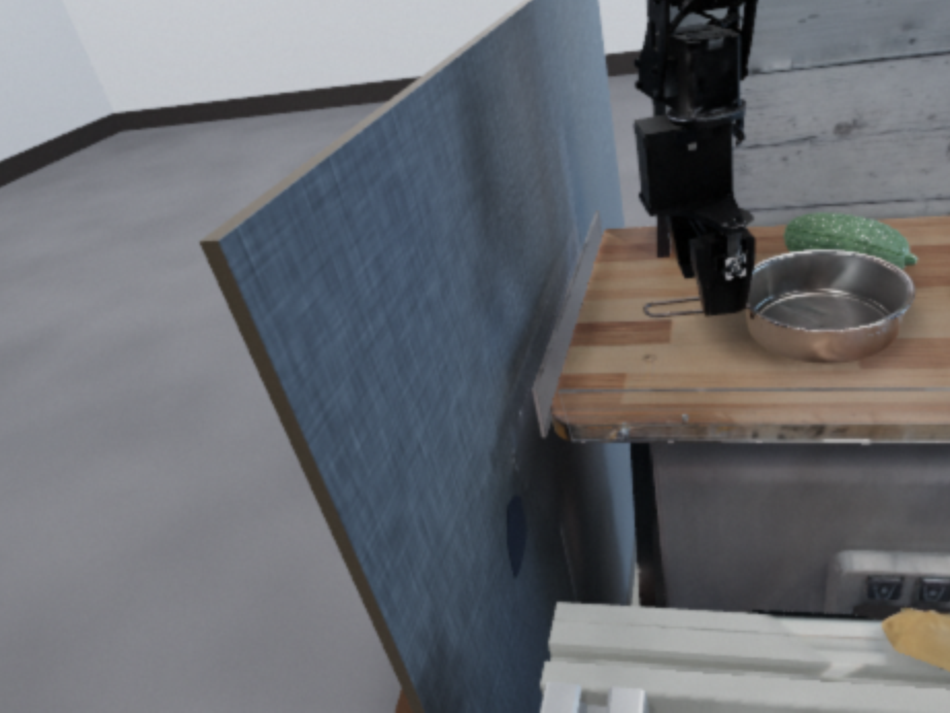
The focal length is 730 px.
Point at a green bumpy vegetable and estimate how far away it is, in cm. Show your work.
Position in the image: (860, 227)
Edge pixels: (785, 228), (908, 246)
Size in the image = sqrt((908 - 785)^2 + (246 - 228)^2) = 124 px
Actual size ≈ 7.8 cm
Depth = focal length * actual size / size in the image = 730 * 7.8 / 124 = 45.9 cm
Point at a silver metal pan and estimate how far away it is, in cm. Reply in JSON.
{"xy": [800, 301], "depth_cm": 47.2}
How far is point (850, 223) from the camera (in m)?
0.47
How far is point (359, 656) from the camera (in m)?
0.90
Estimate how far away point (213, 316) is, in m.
1.79
